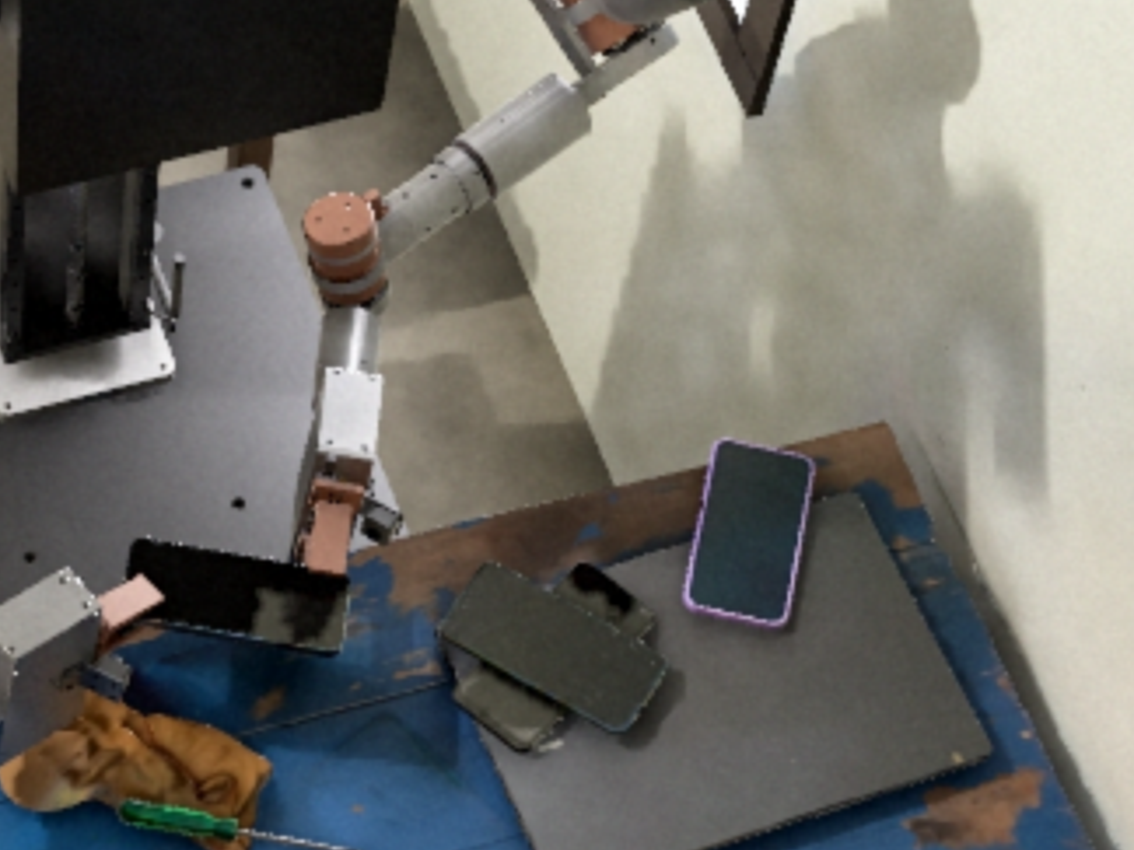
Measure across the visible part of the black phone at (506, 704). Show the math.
Real span ~ 7.5 cm
Endpoints: (468, 675), (545, 735)
Span in pixels = sqrt((545 - 468)**2 + (735 - 675)**2) = 98 px
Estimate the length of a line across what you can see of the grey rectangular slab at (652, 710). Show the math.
Real span ~ 36.3 cm
Endpoints: (494, 763), (923, 621)
Span in pixels = sqrt((923 - 494)**2 + (763 - 621)**2) = 452 px
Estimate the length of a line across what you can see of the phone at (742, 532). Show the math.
Real span ~ 8.2 cm
Endpoints: (696, 523), (800, 544)
Span in pixels = sqrt((800 - 696)**2 + (544 - 523)**2) = 106 px
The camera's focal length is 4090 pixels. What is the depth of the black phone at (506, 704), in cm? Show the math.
Depth = focal length * real span / span in pixels = 4090 * 7.5 / 98 = 313.0 cm
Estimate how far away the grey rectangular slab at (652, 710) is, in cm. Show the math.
Depth = focal length * real span / span in pixels = 4090 * 36.3 / 452 = 328.5 cm
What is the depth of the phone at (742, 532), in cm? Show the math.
Depth = focal length * real span / span in pixels = 4090 * 8.2 / 106 = 316.4 cm
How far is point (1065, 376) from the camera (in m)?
3.01
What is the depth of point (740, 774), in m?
3.10
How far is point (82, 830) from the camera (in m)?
3.09
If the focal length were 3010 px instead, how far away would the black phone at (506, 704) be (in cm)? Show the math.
Depth = focal length * real span / span in pixels = 3010 * 7.5 / 98 = 230.4 cm
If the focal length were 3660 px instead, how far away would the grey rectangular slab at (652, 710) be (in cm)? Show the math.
Depth = focal length * real span / span in pixels = 3660 * 36.3 / 452 = 293.9 cm
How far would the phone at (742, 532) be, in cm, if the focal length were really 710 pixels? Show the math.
Depth = focal length * real span / span in pixels = 710 * 8.2 / 106 = 54.9 cm
